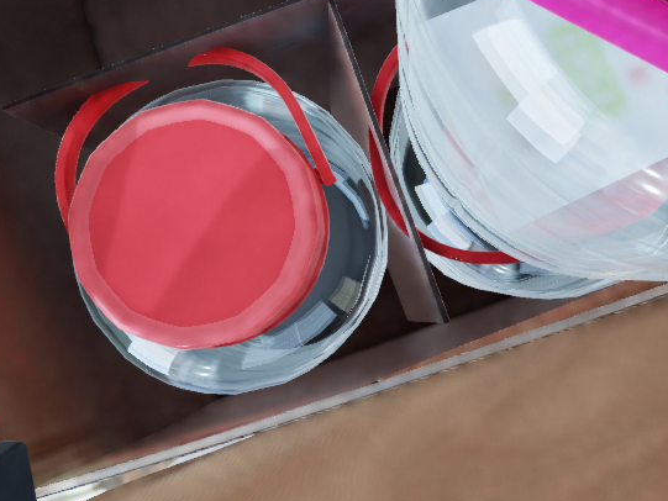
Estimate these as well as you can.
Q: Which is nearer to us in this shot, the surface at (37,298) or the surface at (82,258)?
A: the surface at (82,258)
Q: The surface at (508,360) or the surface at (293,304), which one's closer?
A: the surface at (508,360)
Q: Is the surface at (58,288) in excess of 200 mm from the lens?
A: yes
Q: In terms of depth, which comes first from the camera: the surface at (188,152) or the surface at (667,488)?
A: the surface at (667,488)
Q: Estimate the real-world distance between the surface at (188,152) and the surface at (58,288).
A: 130 mm
